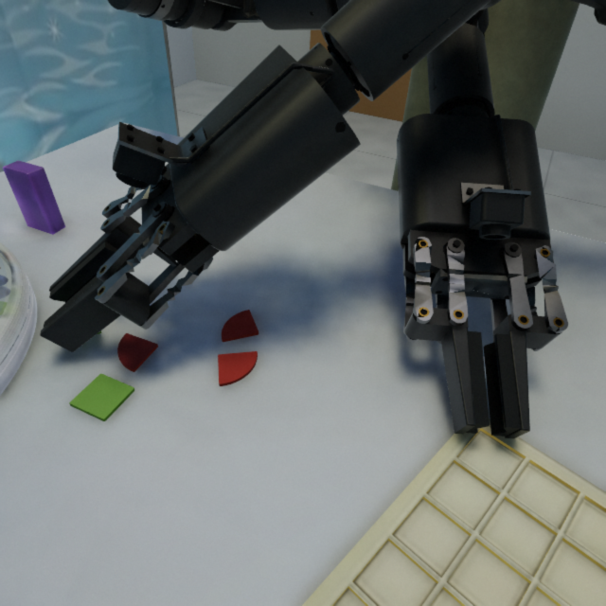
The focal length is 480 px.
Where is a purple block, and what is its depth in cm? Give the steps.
Position in the image: (40, 216)
Endpoints: (20, 161), (51, 233)
Span in the image = sqrt((51 - 20)**2 + (233 - 161)**2) = 78 px
Physical span ~ 6.3 cm
Depth = focal length * physical span / span in the image = 480 * 6.3 / 78 = 38.8 cm
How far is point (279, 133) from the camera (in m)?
0.229
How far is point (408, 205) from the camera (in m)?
0.314
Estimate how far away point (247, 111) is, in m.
0.245
